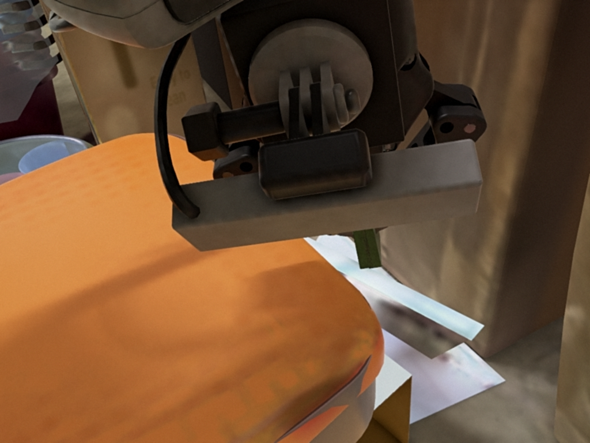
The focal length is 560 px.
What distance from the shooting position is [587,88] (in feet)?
0.990

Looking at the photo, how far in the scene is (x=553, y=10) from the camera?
26.2 centimetres

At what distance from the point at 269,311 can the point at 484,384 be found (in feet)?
0.691

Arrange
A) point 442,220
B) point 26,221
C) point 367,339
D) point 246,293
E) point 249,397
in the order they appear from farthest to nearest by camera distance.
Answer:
point 442,220
point 26,221
point 246,293
point 367,339
point 249,397

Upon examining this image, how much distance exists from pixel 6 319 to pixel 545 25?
0.320 metres

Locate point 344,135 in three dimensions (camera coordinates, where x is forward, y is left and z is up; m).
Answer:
(0.138, -0.012, 0.021)

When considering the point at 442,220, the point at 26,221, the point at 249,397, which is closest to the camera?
the point at 249,397

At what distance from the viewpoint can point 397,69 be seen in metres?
0.209

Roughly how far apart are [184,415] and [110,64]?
37.8 cm

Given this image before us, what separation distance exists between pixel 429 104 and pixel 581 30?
0.309 feet

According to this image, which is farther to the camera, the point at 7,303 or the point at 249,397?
the point at 7,303

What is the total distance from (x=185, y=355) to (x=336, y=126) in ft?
0.544

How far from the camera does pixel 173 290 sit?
12.36 inches

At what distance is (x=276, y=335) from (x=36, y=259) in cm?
16.8

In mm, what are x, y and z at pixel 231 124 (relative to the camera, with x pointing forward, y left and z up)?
(163, 18, 28)

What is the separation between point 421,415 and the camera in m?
0.404

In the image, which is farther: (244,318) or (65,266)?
(65,266)

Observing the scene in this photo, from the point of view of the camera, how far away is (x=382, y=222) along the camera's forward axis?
6.08 inches

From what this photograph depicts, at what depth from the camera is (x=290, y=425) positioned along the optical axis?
249 millimetres

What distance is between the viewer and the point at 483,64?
12.33 inches

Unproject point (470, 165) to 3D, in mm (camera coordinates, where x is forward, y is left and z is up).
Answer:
(138, -43, 14)

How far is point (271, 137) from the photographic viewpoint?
0.653 feet

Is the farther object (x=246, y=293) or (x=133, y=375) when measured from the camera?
(x=246, y=293)
